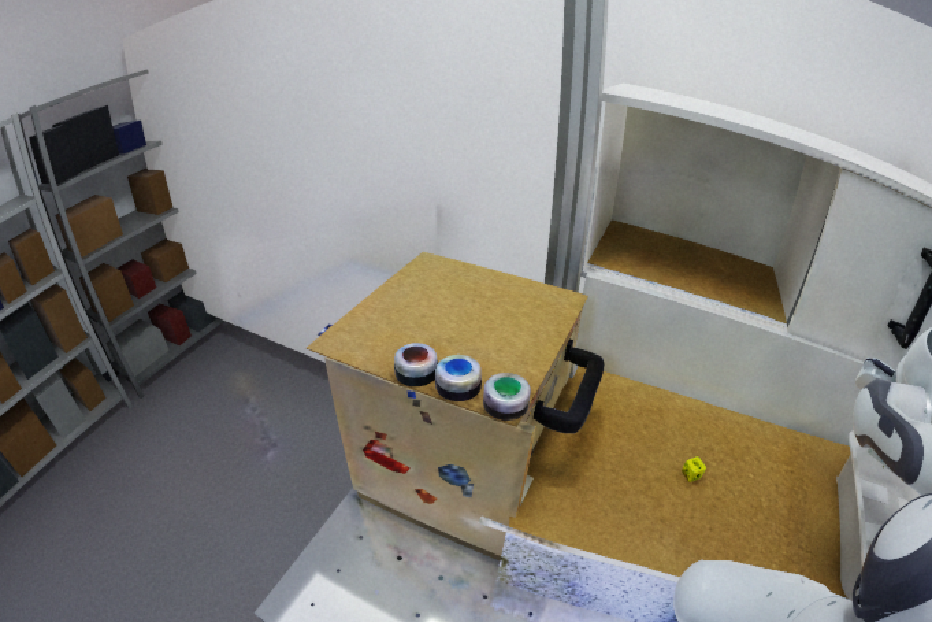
Input: 1.2in wide hole, the blue button located at (452, 382) pass or not
Yes or no?
Output: No.
Input: Can you tell whether the green button located at (518, 403) is broader than 3.5in? Yes or no?
Output: No.
Input: What's the depth of the black handle located at (548, 413) in this frame? [inches]
Output: 30.2in.
